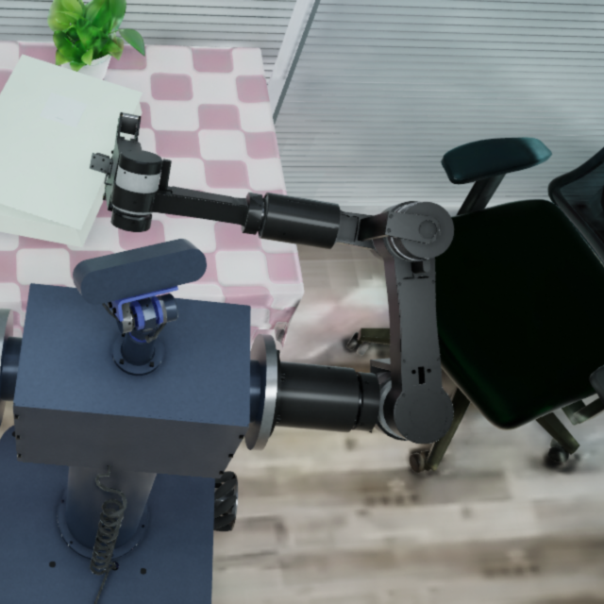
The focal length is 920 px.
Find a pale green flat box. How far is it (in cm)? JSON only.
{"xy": [33, 187], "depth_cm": 157.3}
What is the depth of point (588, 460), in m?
2.455
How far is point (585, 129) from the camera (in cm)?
244.4
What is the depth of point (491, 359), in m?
2.024
